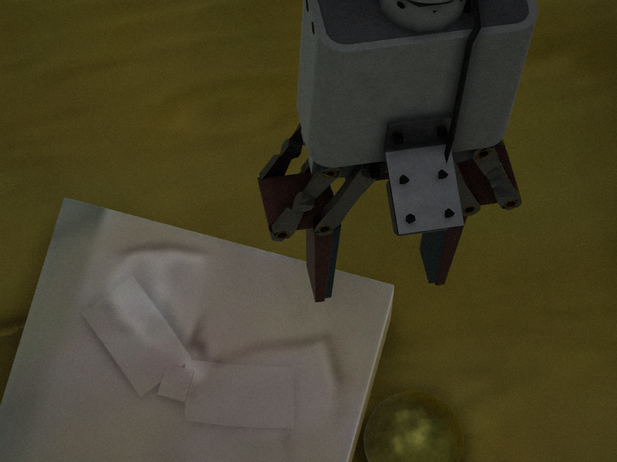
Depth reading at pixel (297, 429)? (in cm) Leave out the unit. 115.1
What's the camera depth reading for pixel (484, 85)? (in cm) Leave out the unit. 97.2
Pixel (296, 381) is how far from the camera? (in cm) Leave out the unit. 115.6
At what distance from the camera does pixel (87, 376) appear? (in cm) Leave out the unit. 115.8
